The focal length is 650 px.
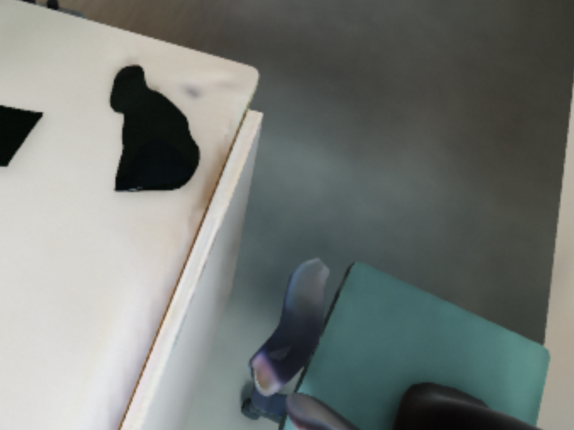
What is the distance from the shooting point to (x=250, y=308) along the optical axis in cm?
191.4

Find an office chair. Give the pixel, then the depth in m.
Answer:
(369, 318), 1.344 m

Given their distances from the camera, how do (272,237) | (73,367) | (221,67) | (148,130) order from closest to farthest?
(73,367) → (148,130) → (221,67) → (272,237)

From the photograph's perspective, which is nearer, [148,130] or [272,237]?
[148,130]

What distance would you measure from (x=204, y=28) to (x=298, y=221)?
2.992 ft

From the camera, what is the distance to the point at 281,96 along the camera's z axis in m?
2.350

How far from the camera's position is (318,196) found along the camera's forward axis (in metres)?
2.149

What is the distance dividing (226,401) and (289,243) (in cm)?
51.8

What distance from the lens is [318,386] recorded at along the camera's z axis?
4.125ft

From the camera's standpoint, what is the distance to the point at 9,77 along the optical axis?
4.241 ft

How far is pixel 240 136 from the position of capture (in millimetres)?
1221

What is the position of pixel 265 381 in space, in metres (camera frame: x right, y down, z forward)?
(-0.036, 0.259, 1.047)

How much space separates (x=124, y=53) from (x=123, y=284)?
1.791 feet

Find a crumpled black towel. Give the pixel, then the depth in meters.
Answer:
[146, 158], 1.208 meters

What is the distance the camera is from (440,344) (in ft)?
4.396

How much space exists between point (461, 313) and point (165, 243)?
2.054 ft

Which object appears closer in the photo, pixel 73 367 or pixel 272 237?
pixel 73 367

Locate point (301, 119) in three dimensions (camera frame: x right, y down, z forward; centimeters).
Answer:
(4.8, -33.8, 230.6)

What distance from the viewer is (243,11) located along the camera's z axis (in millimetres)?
2555
